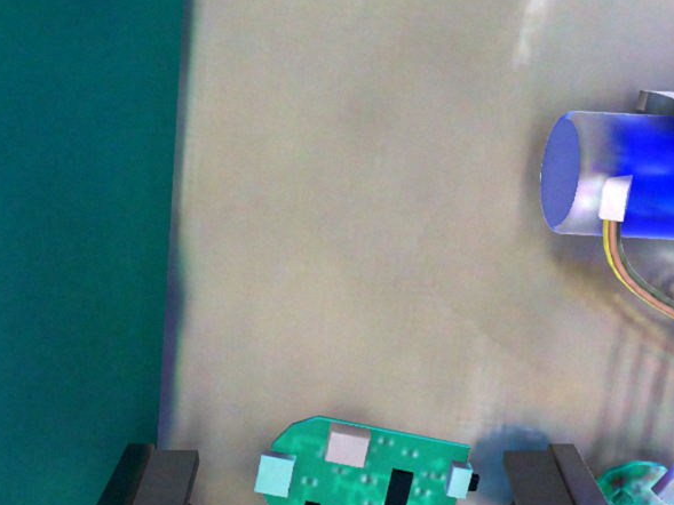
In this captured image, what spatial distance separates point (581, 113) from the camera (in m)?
0.094

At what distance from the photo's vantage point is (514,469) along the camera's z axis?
9.8 cm

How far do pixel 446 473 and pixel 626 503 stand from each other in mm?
34

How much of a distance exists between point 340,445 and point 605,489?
52 mm

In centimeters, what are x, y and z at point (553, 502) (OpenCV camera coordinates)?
(3.2, 3.7, 9.2)

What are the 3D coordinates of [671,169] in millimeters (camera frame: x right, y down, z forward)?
(49, -12, 89)

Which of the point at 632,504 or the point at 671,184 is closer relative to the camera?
the point at 671,184

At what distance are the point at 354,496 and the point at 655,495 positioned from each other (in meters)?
0.057

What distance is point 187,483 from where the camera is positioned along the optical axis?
0.095 metres

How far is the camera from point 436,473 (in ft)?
0.385

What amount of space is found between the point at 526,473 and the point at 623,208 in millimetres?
44

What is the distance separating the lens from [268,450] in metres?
0.116

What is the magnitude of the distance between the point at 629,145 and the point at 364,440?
0.217 feet

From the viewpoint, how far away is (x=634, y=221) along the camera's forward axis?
93 mm

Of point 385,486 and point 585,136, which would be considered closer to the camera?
point 585,136

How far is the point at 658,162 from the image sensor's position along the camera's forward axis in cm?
8.9

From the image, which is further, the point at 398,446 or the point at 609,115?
the point at 398,446

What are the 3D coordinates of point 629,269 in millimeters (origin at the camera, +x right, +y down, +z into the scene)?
(46, 3, 96)

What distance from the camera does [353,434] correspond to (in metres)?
0.112

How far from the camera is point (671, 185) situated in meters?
0.090
